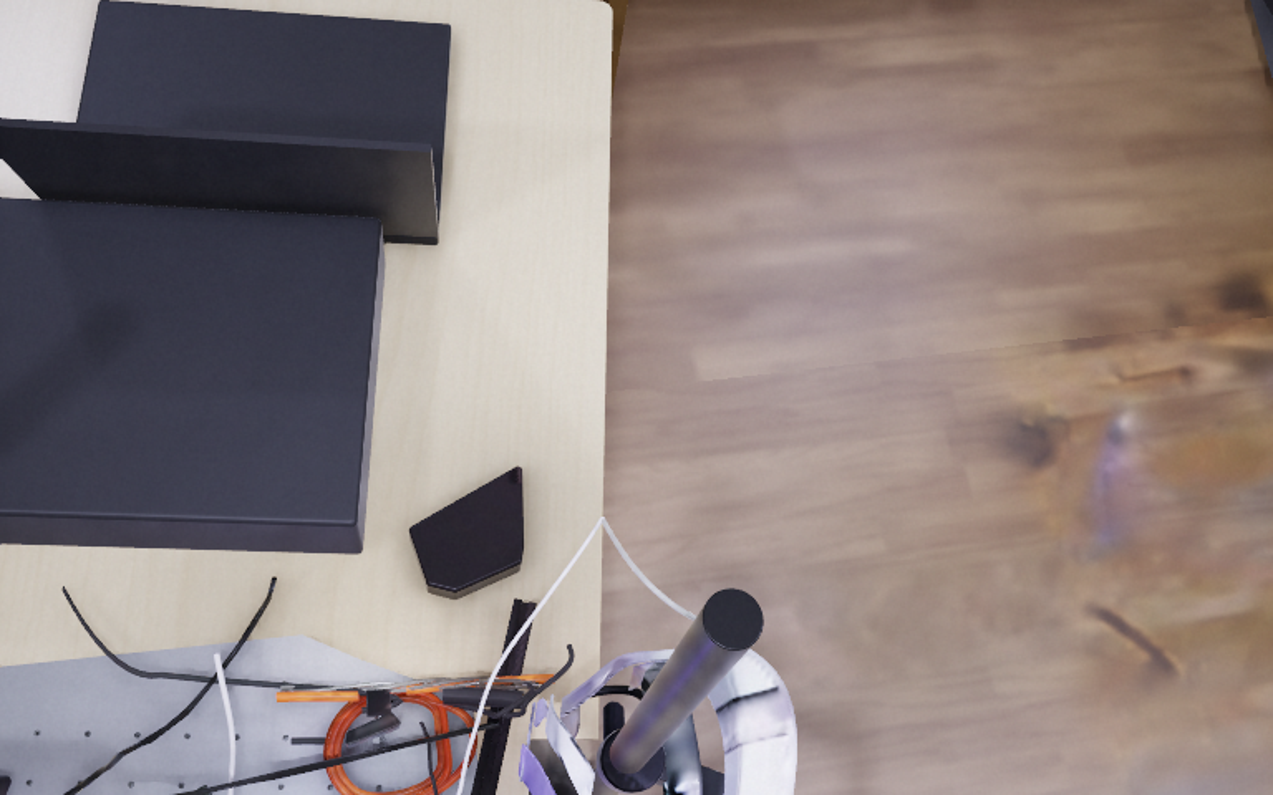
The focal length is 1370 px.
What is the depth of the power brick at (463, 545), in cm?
121.6
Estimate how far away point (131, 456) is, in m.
1.153
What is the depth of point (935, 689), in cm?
200.8
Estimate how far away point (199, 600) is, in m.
1.200
